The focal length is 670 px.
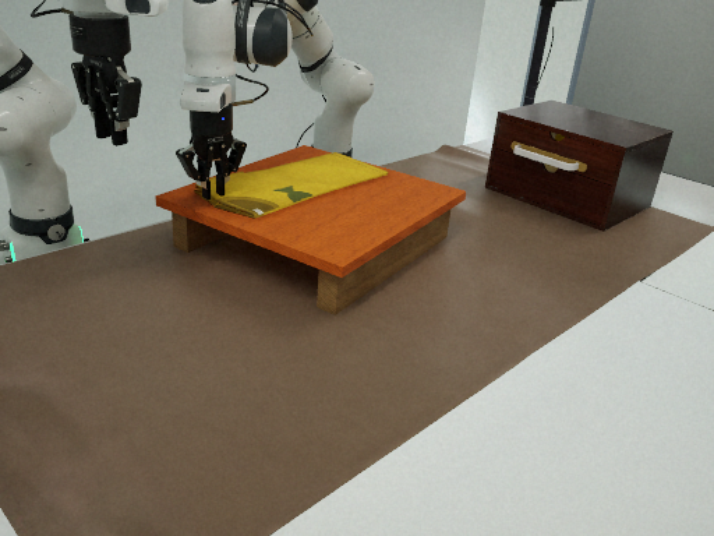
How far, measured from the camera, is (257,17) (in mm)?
1154

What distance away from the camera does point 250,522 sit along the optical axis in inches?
29.17

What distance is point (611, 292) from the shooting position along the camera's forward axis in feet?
4.189

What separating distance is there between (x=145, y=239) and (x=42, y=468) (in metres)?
0.640

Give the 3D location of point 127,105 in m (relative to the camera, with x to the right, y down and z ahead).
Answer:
(-0.310, -0.219, 0.899)

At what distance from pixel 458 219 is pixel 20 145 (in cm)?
92.2

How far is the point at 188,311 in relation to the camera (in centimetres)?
112.1

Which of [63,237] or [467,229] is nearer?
[63,237]

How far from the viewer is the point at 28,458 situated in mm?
794

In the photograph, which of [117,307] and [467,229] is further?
[467,229]

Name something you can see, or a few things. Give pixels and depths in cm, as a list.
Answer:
- dark brown wooden drawer box (593, 169): 153.9 cm
- orange wooden platform (361, 240): 116.4 cm

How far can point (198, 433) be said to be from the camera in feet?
2.837

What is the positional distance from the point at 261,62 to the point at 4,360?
64.7 centimetres

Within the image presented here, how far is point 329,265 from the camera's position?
1085 millimetres

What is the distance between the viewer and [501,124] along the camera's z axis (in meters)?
1.680

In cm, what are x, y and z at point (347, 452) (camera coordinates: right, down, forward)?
(-1.2, 23.6, 84.9)

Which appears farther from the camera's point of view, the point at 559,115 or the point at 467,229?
the point at 559,115

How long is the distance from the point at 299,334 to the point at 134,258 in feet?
1.313
